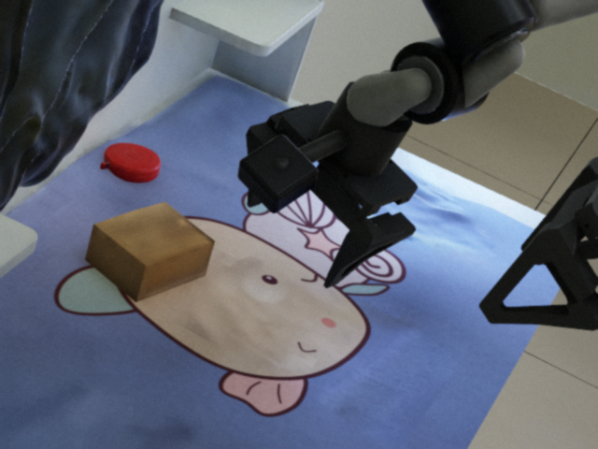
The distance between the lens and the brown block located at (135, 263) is 1.25 meters.
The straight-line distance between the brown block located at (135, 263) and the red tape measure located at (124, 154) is 0.20 meters.
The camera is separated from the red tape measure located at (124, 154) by 1.42 meters.
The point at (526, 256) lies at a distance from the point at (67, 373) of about 0.38 meters.
